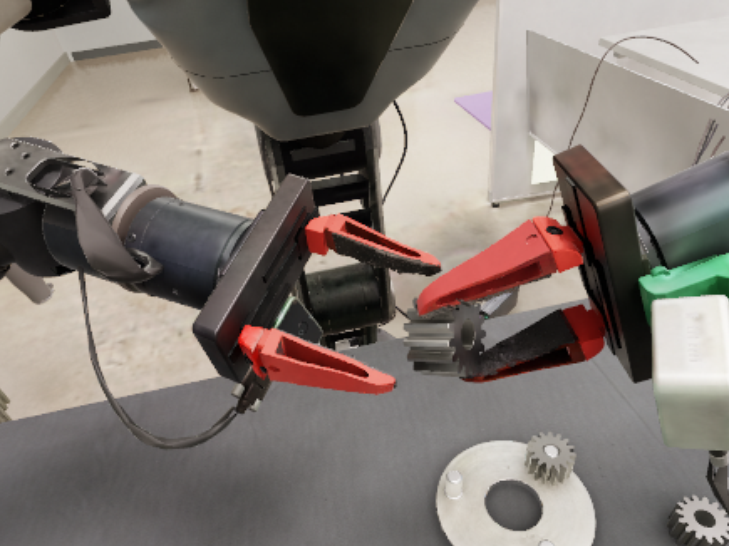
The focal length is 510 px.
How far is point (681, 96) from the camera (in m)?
1.368
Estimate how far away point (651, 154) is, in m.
1.566
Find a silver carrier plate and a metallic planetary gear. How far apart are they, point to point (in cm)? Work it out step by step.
Silver carrier plate: pixel (470, 483), depth ≈ 48.2 cm
Metallic planetary gear: pixel (535, 464), depth ≈ 47.3 cm
Gap across the image ≈ 6.1 cm
Depth gap = 48.2 - 47.3 = 0.9 cm
Distance = √(gap across the image² + depth gap²) = √(6.1² + 0.9²) = 6.2 cm
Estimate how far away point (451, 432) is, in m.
0.536
